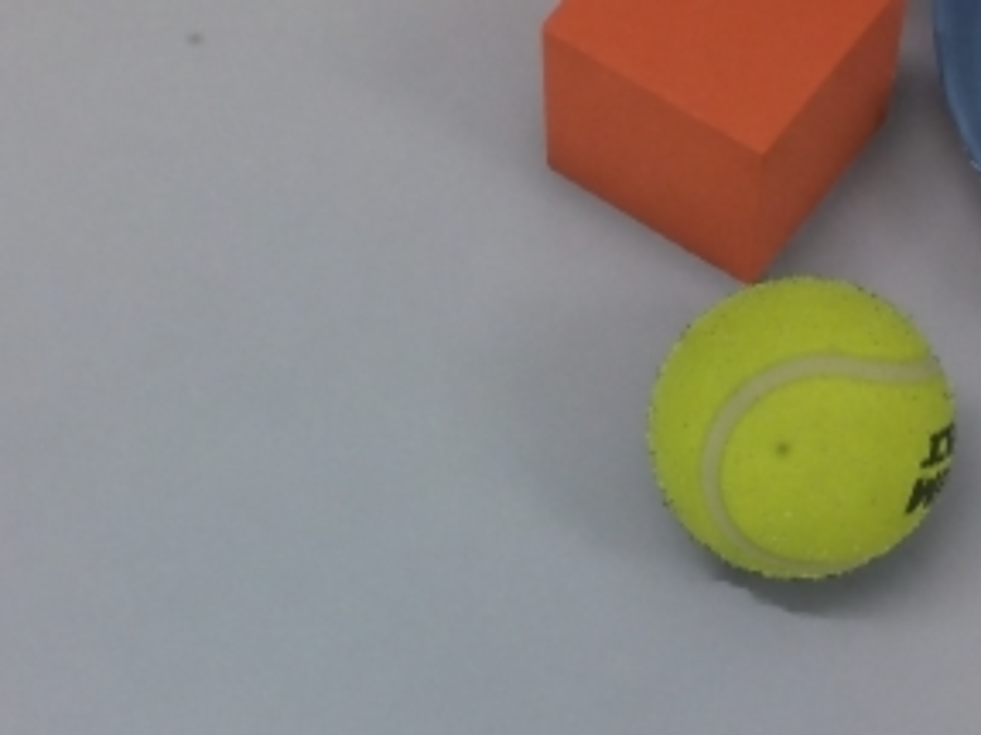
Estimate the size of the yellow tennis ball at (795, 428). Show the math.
Actual size ≈ 6.5 cm
Edge pixels: (663, 489), (939, 364)
Size in pixels = √((939 - 663)² + (489 - 364)²) = 303 px
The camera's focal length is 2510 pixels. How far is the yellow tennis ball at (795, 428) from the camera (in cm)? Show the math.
Distance from the camera = focal length · actual size / size in pixels = 2510 · 6.5 / 303 = 53.8 cm
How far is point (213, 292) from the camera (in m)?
0.630
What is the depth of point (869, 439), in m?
0.529
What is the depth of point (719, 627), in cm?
58.0
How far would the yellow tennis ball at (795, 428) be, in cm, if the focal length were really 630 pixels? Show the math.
Distance from the camera = focal length · actual size / size in pixels = 630 · 6.5 / 303 = 13.5 cm
